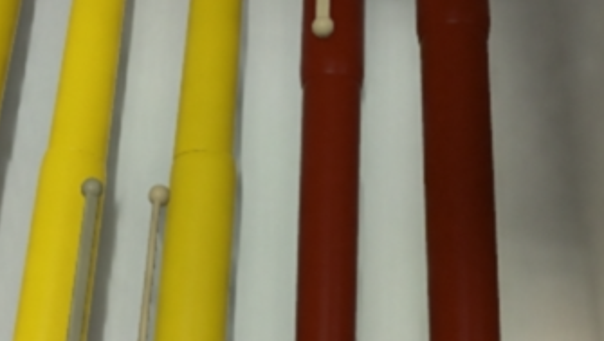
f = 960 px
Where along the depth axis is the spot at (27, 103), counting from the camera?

223 millimetres or so.

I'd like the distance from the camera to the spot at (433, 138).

Somewhere near 183 millimetres.

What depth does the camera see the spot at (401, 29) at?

I'd estimate 234 millimetres.

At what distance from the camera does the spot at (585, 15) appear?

Somewhere near 221 millimetres.

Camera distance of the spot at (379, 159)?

Approximately 218 millimetres.

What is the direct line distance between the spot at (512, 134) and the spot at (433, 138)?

About 45 millimetres.

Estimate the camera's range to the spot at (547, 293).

205 millimetres, roughly.

